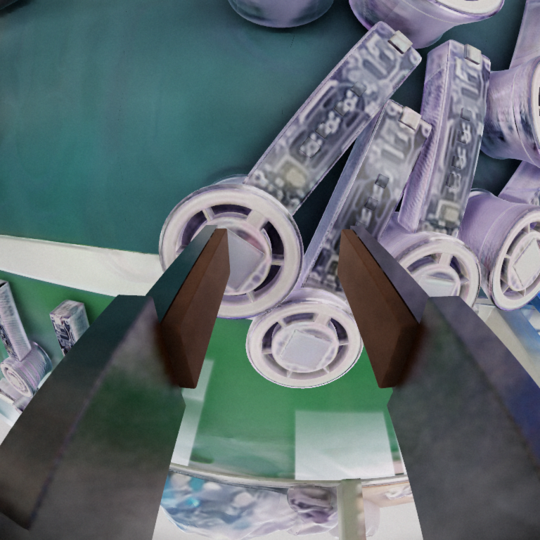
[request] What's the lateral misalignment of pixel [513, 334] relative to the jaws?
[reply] 0.18 meters to the right
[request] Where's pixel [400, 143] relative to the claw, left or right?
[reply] right
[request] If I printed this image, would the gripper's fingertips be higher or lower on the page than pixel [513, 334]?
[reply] higher
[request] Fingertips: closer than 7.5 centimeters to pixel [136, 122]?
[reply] no
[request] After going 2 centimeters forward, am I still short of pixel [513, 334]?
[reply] yes
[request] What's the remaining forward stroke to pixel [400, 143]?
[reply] 0.04 meters
